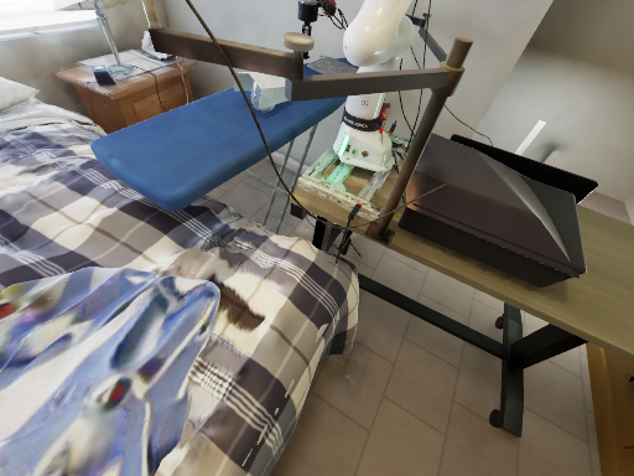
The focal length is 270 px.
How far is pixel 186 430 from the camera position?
512 millimetres

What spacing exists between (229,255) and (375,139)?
579mm

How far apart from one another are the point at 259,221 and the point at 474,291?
4.770ft

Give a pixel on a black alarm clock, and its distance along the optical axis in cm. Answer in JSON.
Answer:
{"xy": [103, 72], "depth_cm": 140.5}

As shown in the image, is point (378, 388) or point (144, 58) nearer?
point (378, 388)

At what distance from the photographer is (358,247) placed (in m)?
1.826

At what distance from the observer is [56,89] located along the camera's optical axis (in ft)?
5.317

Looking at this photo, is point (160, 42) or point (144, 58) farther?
point (144, 58)

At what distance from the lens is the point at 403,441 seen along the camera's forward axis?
1159 millimetres

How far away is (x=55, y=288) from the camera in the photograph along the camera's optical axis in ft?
1.993

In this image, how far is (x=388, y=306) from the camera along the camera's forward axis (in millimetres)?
1565

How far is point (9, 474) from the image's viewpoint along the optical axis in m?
0.405

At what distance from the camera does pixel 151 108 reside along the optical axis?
171.0cm

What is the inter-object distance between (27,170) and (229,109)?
0.679 metres

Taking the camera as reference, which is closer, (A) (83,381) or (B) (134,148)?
(A) (83,381)

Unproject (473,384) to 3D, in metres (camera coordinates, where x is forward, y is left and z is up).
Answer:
(1.346, -0.768, -0.719)

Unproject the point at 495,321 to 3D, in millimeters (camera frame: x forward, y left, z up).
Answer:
(1578, -1028, -480)

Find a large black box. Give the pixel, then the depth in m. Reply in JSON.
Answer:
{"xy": [531, 218], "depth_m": 0.621}

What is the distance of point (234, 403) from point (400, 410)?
0.981 m
